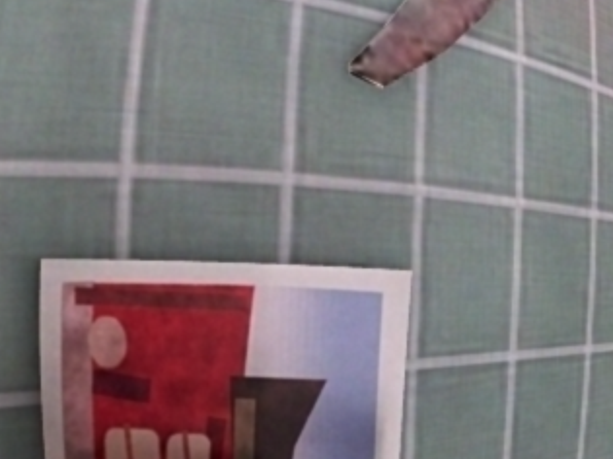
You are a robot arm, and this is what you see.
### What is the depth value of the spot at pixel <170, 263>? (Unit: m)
0.137 m

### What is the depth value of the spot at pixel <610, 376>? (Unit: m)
0.210 m

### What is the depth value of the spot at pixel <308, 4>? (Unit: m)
0.158 m

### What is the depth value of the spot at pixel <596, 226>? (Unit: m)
0.207 m

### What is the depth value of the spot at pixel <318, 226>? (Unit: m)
0.157 m

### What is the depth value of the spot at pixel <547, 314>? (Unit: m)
0.194 m

